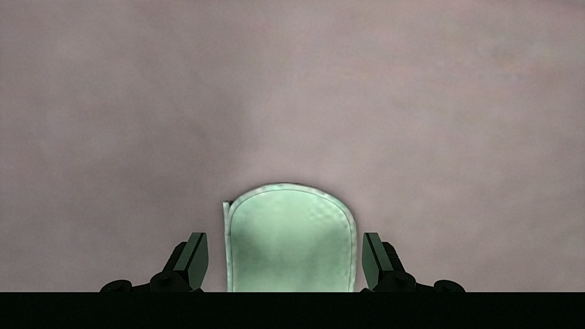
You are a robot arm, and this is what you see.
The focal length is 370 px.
Q1. Could you estimate how far the spot at x=223, y=247 is from the camera? Answer in mm. Just the number.
A1. 241

Q2. Could you estimate how far the spot at x=214, y=64 is from the camera? Answer in mm. Just the number.
A2. 204

Q3. Could you estimate how far the spot at x=463, y=199 is from the camera? Answer in mm. Just the number.
A3. 231

Q4. Could you estimate how far the spot at x=391, y=106 is from the camera? Answer in mm. Just the number.
A4. 212

Q5. Could you estimate how far the spot at x=450, y=175 is from the camera? Answer in mm. Just the number.
A5. 225

Q6. Could you estimate how far the spot at x=571, y=136 is from the camera? Answer in mm. Just the number.
A6. 218

Q7. Let me check the distance from the spot at x=223, y=247 to the spot at x=450, y=175. Answer in mm. Just the number.
A7. 149

Q8. Camera distance of the spot at x=469, y=63? Answer in mm. Just the number.
A8. 204

